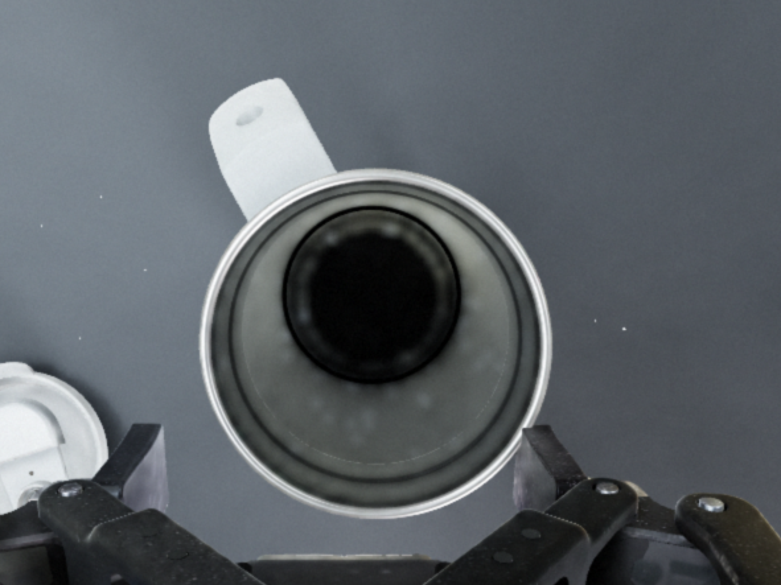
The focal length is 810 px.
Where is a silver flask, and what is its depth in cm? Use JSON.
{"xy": [386, 384], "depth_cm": 41.6}
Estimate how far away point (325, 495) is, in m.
0.198
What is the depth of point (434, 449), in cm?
23.8
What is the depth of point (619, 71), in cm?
40.4
